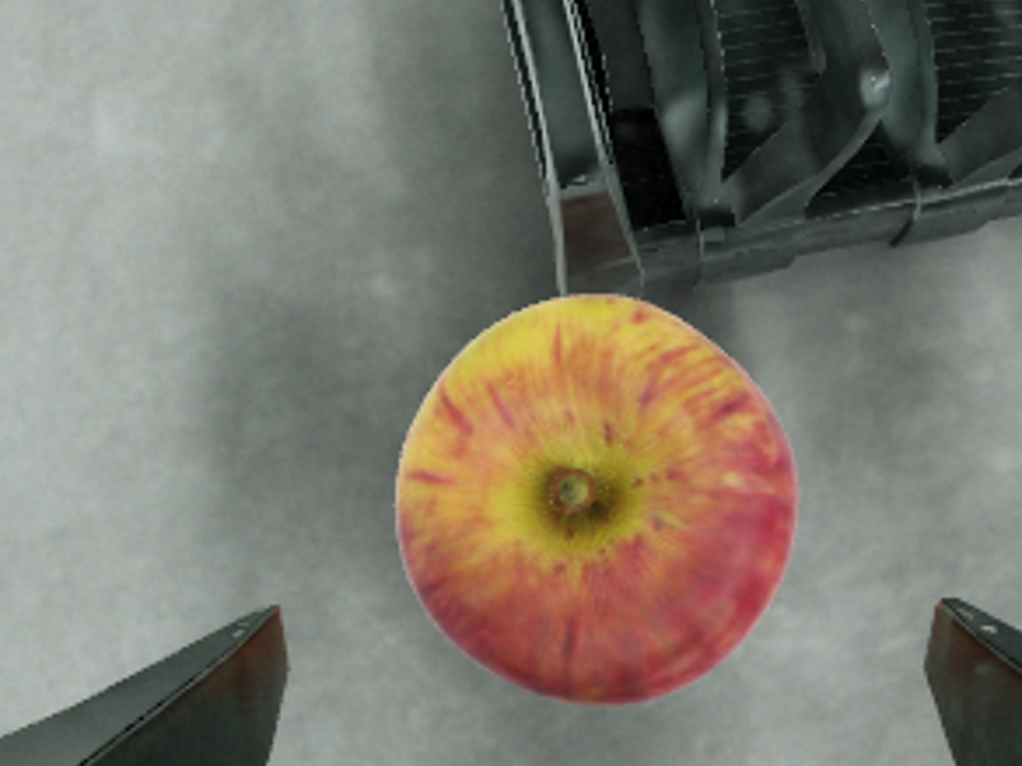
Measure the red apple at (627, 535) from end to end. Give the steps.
Actual size ≈ 6.3 cm
Edge pixels: (452, 360), (738, 647)
Size in pixels = sqrt((738 - 452)^2 + (647 - 360)^2) = 405 px
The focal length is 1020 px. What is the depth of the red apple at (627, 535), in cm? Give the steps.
Distance = focal length * actual size / size in pixels = 1020 * 6.3 / 405 = 15.9 cm
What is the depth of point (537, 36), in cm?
14.3
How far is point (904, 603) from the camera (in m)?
0.215
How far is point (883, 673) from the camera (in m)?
0.213
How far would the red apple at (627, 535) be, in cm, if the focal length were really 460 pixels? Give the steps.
Distance = focal length * actual size / size in pixels = 460 * 6.3 / 405 = 7.2 cm
